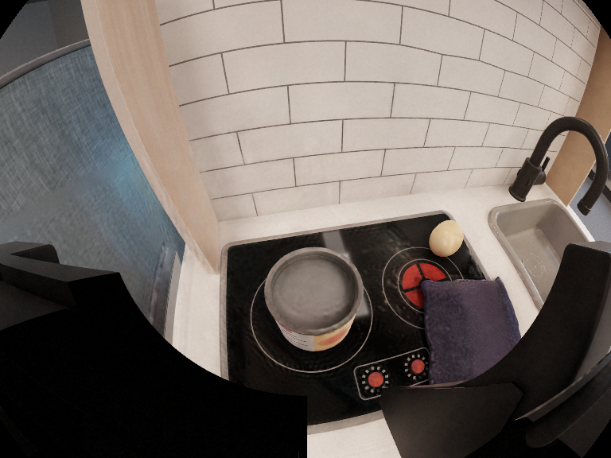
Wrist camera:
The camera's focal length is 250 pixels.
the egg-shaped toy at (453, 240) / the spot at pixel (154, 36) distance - 0.30 m
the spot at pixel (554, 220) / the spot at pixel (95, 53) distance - 0.61 m
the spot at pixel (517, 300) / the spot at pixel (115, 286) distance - 0.31 m
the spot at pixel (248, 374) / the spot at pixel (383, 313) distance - 0.12 m
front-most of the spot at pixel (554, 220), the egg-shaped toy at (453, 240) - the egg-shaped toy at (453, 240)
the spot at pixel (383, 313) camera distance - 0.20 m
